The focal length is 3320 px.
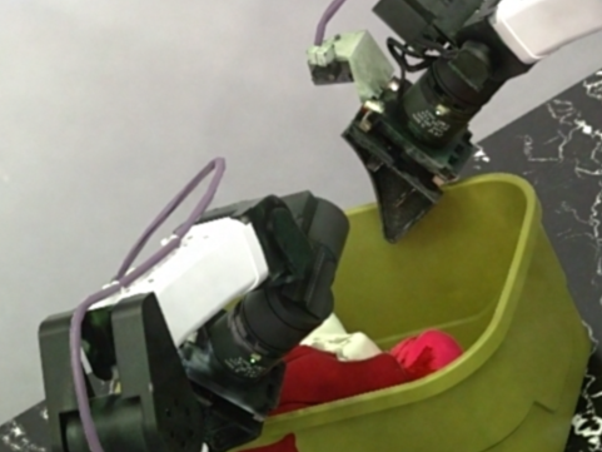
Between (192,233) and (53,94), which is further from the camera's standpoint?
(53,94)

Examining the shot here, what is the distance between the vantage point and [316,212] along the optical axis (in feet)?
8.64

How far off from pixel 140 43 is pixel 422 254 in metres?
0.40

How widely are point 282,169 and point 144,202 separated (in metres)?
0.14

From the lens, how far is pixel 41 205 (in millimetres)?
3184

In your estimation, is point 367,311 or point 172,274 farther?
point 367,311

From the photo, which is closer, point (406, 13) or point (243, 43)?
point (406, 13)

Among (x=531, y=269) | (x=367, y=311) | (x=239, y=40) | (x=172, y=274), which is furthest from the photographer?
(x=239, y=40)

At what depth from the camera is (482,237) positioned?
2874 mm

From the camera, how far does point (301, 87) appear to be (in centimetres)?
320.0

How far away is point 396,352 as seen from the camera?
9.283 feet

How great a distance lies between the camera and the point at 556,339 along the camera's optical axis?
277.5cm

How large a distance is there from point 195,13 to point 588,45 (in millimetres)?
400

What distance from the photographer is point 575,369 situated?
2.81 metres

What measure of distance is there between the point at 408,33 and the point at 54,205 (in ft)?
1.78

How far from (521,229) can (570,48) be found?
446mm

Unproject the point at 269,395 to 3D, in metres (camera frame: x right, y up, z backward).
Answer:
(-0.025, -0.136, -2.662)

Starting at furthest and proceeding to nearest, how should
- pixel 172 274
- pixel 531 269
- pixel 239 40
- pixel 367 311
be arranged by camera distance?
pixel 239 40 → pixel 367 311 → pixel 531 269 → pixel 172 274

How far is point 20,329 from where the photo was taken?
323.4 cm

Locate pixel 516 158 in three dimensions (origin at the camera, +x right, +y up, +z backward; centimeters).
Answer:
(20.6, 6.5, -318.6)

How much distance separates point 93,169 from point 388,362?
545mm

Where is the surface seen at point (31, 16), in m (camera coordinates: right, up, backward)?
(-0.251, 0.195, -3.101)

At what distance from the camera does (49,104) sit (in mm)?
3142
